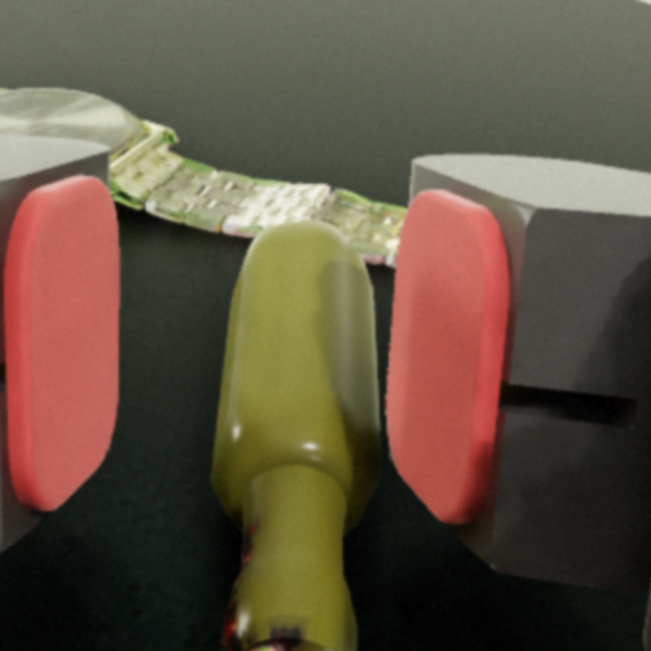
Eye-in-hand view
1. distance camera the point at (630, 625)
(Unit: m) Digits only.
0.163
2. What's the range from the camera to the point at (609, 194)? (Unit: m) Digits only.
0.135
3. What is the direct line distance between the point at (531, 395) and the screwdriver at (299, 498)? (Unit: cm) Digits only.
3.4
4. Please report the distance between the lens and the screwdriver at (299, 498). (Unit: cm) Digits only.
15.3
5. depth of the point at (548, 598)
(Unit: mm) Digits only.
167
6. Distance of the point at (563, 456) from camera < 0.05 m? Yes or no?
no
